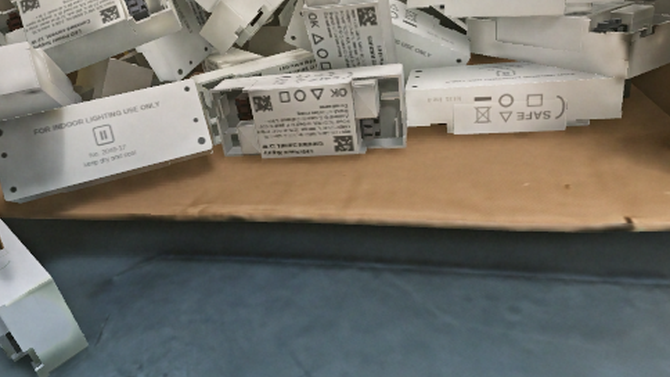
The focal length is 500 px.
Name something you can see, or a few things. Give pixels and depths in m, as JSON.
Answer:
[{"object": "white driver", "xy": [467, 97], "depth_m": 0.235}, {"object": "white component", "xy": [15, 276], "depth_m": 0.179}]

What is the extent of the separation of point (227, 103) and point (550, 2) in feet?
0.525

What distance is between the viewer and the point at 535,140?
23.3cm

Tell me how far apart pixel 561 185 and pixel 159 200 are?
0.174m

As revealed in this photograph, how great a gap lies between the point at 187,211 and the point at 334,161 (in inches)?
2.88

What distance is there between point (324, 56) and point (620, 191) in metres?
0.141

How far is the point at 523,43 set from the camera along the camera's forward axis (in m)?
0.251

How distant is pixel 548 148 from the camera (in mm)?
224

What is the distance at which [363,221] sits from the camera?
0.197m

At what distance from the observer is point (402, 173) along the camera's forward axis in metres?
0.222

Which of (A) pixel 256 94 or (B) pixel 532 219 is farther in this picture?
(A) pixel 256 94

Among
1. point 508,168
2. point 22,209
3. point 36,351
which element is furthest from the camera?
point 22,209

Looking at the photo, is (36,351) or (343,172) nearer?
(36,351)

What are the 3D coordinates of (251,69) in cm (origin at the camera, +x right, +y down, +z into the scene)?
(-4.6, -6.5, 26.9)

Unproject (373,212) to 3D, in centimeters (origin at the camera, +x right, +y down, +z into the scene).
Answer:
(1.5, 0.9, 19.7)

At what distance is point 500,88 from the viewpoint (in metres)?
0.230

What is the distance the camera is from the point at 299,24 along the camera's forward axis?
26.1 cm

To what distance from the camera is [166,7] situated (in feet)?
0.851
